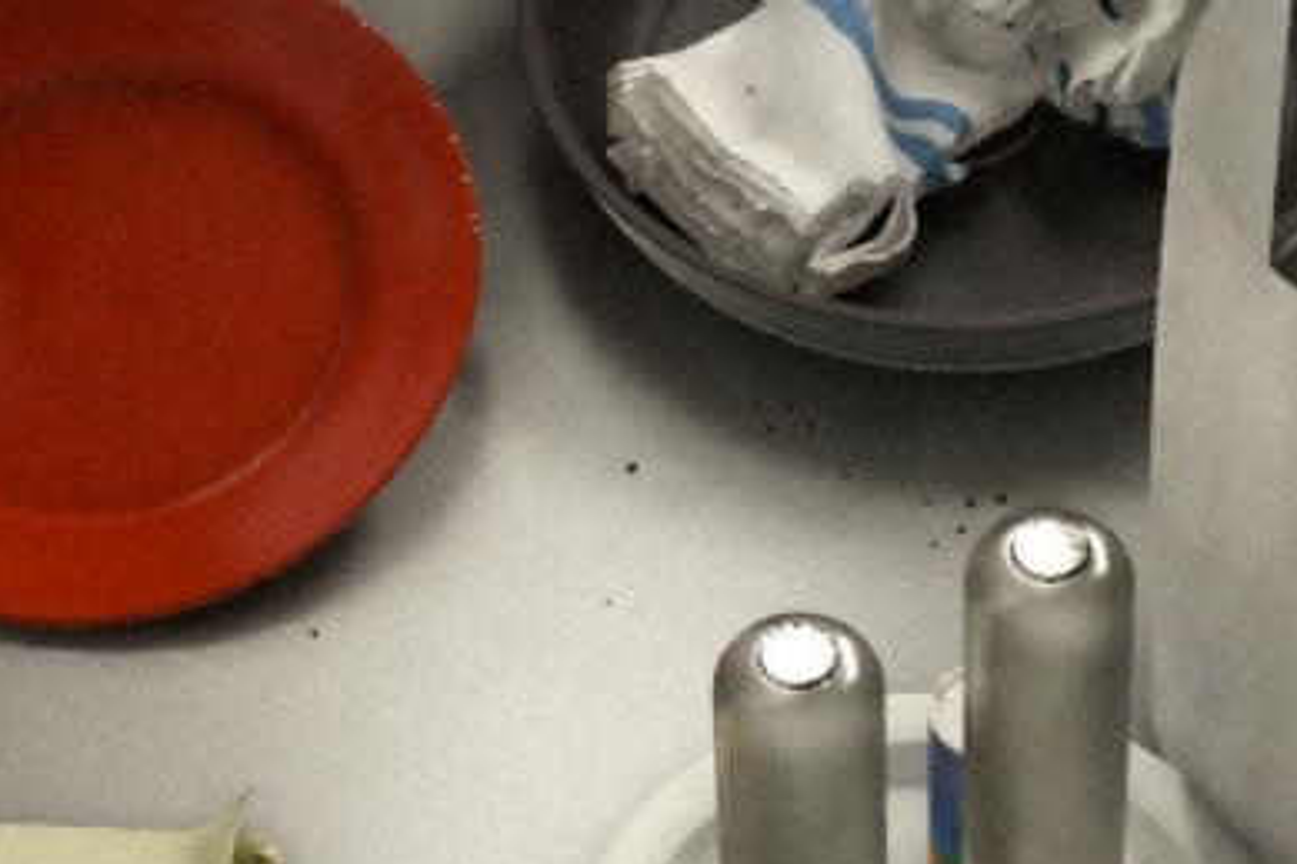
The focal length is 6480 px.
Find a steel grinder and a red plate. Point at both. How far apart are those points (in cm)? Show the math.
Steel grinder: pixel (1071, 688), depth ≈ 188.9 cm
Red plate: pixel (108, 361), depth ≈ 221.2 cm
Gap across the image ≈ 32.6 cm
Depth gap = 221.2 - 188.9 = 32.3 cm
Distance = sqrt(gap across the image^2 + depth gap^2) = sqrt(32.6^2 + 32.3^2) = 45.9 cm
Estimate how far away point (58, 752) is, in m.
2.128
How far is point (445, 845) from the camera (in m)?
2.098
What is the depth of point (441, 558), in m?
2.176
